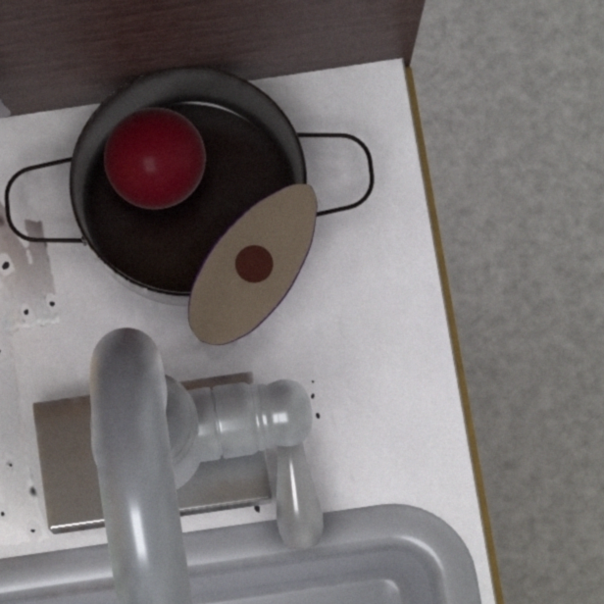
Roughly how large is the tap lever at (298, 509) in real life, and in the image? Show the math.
Real span ≈ 3.9 cm
Opposite edges: (294, 445), (301, 549)
Apparent span = √((301 − 294)² + (549 − 445)²) = 104 px
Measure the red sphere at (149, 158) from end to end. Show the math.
Real span ≈ 3.8 cm
Opposite edges: (103, 158), (205, 158)
Apparent span = 205 − 103 = 102 px
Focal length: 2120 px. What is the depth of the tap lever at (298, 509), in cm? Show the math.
Distance from the camera = focal length × real span / apparent span = 2120 × 3.9 / 104 = 79.5 cm
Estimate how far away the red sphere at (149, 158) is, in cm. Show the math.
Distance from the camera = focal length × real span / apparent span = 2120 × 3.8 / 102 = 79.0 cm
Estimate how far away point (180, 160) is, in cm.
77.7
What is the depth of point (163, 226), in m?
0.807
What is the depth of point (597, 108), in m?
1.326
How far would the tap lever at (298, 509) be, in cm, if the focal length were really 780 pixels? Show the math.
Distance from the camera = focal length × real span / apparent span = 780 × 3.9 / 104 = 29.2 cm
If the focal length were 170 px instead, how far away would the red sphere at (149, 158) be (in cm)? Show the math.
Distance from the camera = focal length × real span / apparent span = 170 × 3.8 / 102 = 6.3 cm
